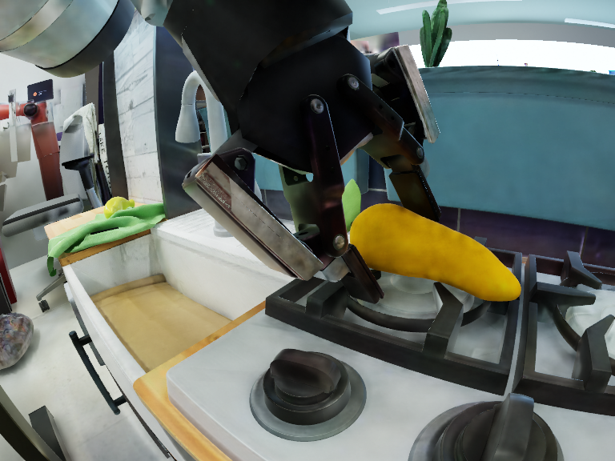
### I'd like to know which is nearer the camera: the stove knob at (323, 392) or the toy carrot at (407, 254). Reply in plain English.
It looks like the stove knob is nearer.

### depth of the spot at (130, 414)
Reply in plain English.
Looks like 682 mm.

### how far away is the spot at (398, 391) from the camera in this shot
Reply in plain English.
It's 112 mm away.

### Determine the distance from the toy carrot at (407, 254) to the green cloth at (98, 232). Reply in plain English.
Close to 436 mm.

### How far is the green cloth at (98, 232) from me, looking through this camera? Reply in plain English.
386 mm.

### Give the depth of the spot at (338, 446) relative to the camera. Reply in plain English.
About 91 mm.

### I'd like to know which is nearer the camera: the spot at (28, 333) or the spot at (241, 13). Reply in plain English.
The spot at (241, 13), by the look of it.

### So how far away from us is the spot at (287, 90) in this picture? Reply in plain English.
Its depth is about 114 mm.

